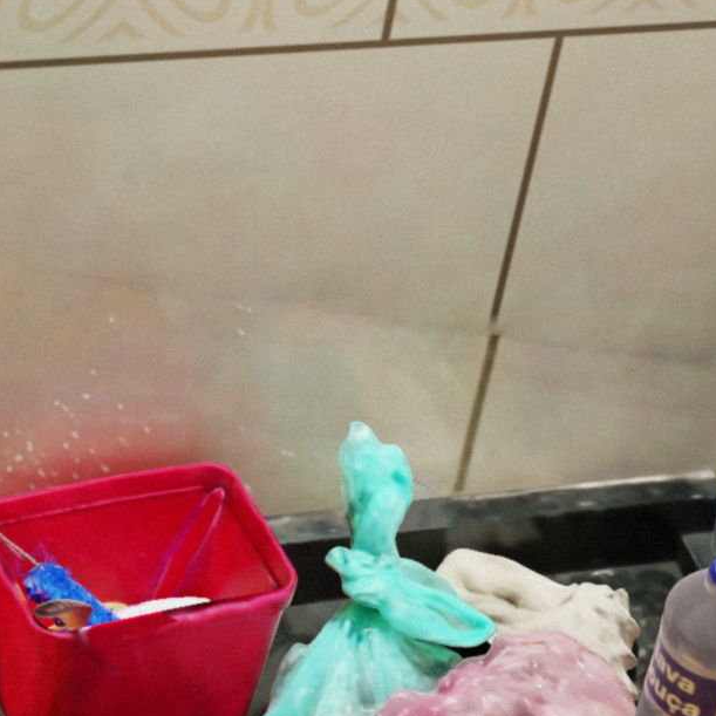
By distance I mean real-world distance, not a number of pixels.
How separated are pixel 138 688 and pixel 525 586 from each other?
0.872 ft

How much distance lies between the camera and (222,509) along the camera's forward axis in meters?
1.92

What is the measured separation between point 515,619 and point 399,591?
0.11m

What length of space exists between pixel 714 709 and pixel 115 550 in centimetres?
37.3

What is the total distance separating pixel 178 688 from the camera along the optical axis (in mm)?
1858

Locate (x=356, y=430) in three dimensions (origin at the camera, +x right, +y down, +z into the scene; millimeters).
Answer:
(-1, 42, 1868)

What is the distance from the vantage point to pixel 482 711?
1843 millimetres

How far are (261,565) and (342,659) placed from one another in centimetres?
7.4

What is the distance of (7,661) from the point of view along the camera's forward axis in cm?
185.7

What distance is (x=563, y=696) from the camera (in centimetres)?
187.6

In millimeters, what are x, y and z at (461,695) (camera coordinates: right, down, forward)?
(59, 193, 1857)

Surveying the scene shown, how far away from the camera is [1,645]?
73.25 inches

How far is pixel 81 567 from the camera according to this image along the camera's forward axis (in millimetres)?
1910

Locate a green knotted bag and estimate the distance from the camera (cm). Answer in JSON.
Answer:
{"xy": [404, 636], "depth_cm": 187.5}

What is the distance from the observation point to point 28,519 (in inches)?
73.65
